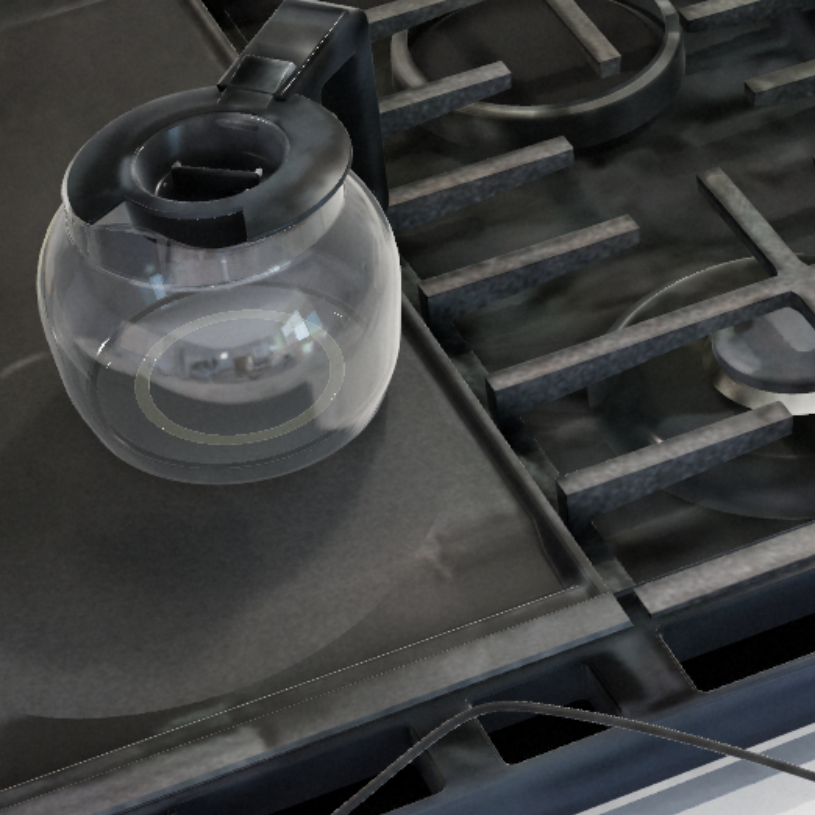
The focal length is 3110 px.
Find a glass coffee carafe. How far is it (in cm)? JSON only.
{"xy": [206, 264], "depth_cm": 99.3}
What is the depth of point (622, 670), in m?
0.97
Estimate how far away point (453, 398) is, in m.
1.08
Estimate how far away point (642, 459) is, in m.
1.05
